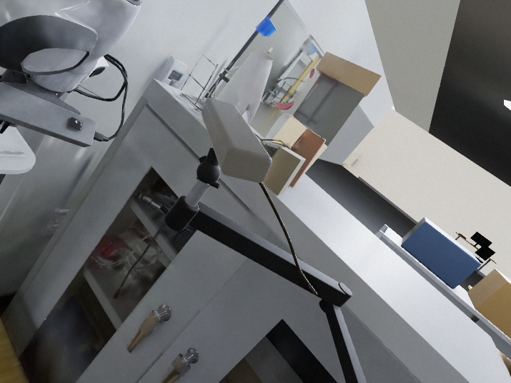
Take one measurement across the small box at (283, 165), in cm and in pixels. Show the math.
Physical span ≈ 8.8 cm
Edge pixels: (269, 187), (293, 151)
Span in the image = √((293 - 269)² + (187 - 151)²) = 43 px
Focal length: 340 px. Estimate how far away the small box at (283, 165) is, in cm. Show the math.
Depth = focal length × physical span / span in the image = 340 × 8.8 / 43 = 69.6 cm
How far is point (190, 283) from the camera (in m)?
0.727
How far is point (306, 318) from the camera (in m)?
0.599
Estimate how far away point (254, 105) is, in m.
0.750
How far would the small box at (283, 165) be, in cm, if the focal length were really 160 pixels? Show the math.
Depth = focal length × physical span / span in the image = 160 × 8.8 / 43 = 32.7 cm
